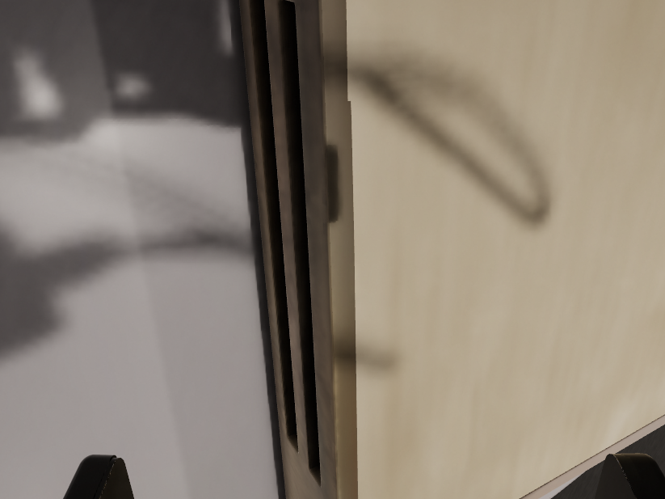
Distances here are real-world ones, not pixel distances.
The segment joining point (216,327) and point (414,384) has a length of 8 centimeters.
Of point (204,455) and point (377,55), the one farther from the camera is point (204,455).
The depth of point (414,384) is 22 centimeters.
The estimated depth of point (224,400) from the camera is 25 centimeters.
The distance from the camera to point (625,45) comes out to 20 centimeters.
Of point (216,327) and point (401,302), the camera is farther from point (216,327).
The actual distance between point (625,45) and point (204,455) is close to 22 centimeters.
